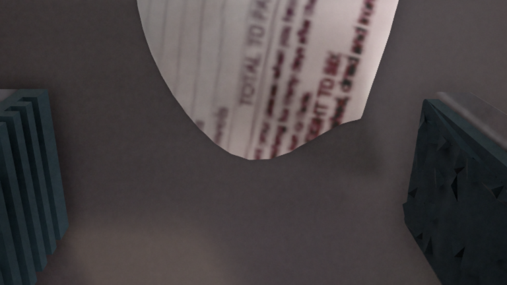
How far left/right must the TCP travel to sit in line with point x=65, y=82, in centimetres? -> 3.0 cm left
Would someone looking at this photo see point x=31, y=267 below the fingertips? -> yes
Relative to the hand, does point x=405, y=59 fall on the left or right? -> right
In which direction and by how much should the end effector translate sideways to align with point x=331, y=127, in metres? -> 0.019 m right
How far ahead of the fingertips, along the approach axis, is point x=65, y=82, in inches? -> roughly 0.5 in
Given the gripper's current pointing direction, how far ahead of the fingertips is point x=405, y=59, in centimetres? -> roughly 2.8 cm
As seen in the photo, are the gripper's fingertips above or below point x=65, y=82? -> below
